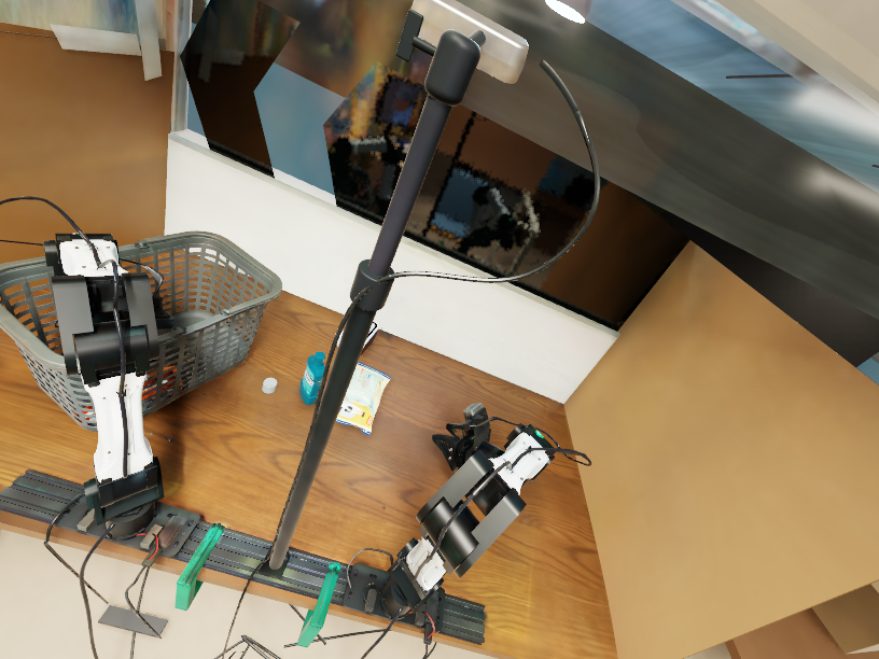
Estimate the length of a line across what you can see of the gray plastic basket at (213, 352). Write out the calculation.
True size ≈ 37.7 cm
Opposite edges: (194, 230), (216, 377)
Size in the image = √((216 − 194)² + (377 − 230)²) = 149 px
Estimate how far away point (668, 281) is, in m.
1.14
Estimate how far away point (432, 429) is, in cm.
108.5
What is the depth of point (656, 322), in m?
1.12
